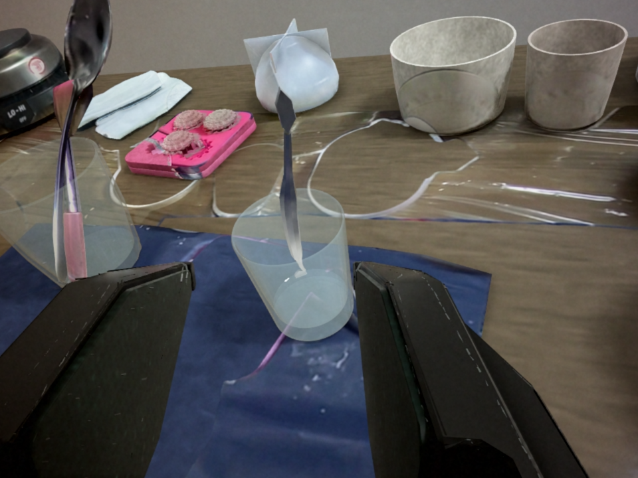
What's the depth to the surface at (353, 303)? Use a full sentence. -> The surface at (353, 303) lies at roughly 24.4 centimetres from the camera.
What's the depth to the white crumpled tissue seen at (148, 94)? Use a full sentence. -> The white crumpled tissue seen at (148, 94) lies at roughly 50.6 centimetres from the camera.
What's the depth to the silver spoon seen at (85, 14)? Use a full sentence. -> The silver spoon seen at (85, 14) lies at roughly 26.9 centimetres from the camera.
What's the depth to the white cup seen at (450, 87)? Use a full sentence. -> The white cup seen at (450, 87) lies at roughly 31.5 centimetres from the camera.
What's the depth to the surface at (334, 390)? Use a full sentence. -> The surface at (334, 390) lies at roughly 21.0 centimetres from the camera.
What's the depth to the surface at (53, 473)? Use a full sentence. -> The surface at (53, 473) lies at roughly 4.2 centimetres from the camera.
